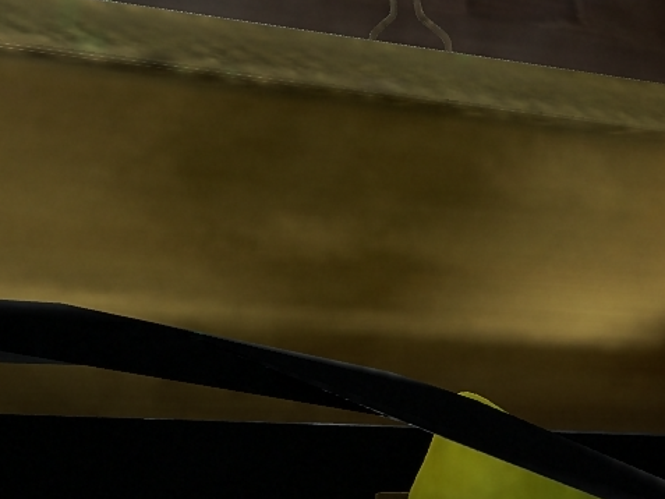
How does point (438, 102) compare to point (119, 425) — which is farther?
point (119, 425)

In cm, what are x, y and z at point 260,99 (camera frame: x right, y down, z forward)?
(-1.0, -2.0, 13.8)

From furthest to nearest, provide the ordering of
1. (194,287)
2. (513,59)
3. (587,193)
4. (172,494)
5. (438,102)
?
(513,59) → (172,494) → (194,287) → (587,193) → (438,102)

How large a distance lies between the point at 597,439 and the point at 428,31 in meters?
0.162

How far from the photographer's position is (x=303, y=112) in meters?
0.142

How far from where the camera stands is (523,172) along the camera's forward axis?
160mm

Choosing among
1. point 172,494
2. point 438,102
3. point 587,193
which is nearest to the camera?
point 438,102

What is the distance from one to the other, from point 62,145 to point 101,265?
0.121 feet

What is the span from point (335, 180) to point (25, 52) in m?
0.051

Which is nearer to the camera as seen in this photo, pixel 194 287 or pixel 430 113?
pixel 430 113

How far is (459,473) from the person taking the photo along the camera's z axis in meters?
0.144

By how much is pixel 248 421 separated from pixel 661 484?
0.207m

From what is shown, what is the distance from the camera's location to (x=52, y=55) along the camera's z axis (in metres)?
0.127

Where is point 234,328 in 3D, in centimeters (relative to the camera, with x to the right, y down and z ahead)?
(-1.9, 1.5, 20.5)

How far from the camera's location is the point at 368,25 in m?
0.366

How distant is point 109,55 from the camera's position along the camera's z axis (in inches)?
5.06

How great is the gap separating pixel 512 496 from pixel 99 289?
84mm

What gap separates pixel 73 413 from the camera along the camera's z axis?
9.50 inches

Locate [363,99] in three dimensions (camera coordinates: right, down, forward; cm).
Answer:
(0.4, -2.0, 14.0)

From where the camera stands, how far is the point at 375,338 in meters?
0.215

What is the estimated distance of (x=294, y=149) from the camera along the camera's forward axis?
15.0cm

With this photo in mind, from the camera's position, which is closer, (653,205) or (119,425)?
(653,205)
